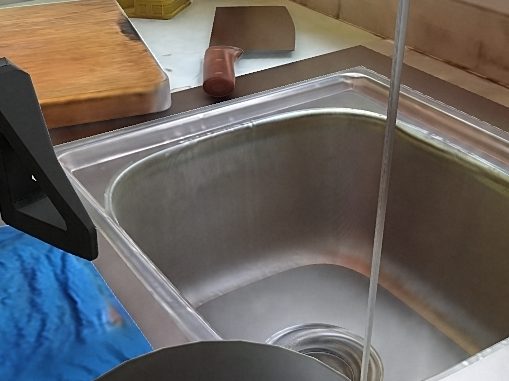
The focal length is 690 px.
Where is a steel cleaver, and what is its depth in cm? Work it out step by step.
Pixel: (256, 36)
Opposite edges: (205, 51), (291, 51)
Apparent size = 291 − 205 = 86 px
Actual size ≈ 9.4 cm
Distance = focal length × actual size ÷ apparent size = 690 × 9.4 ÷ 86 = 75.4 cm
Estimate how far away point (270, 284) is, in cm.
71.2
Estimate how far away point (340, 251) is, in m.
0.749
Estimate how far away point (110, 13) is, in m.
0.808
